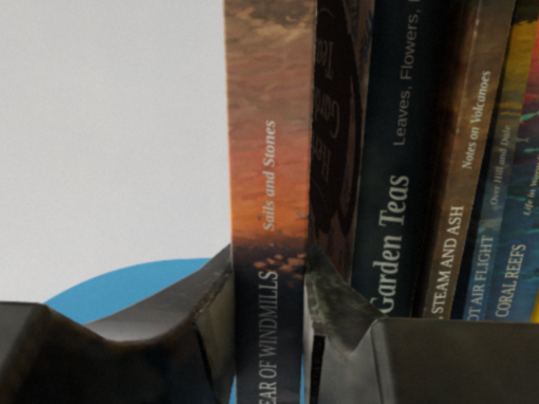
Along the approach axis only, how far from the fingertips to the spot at x=202, y=149? Use a full sentence.
Answer:
The gripper's remaining advance to be level with the spot at x=202, y=149 is 320 mm.
Estimate how far the spot at x=202, y=149 sits to the left or right of the gripper tips. Use a full sentence.
Answer:
To be in line with the spot at x=202, y=149, the fingertips should slide 126 mm left.
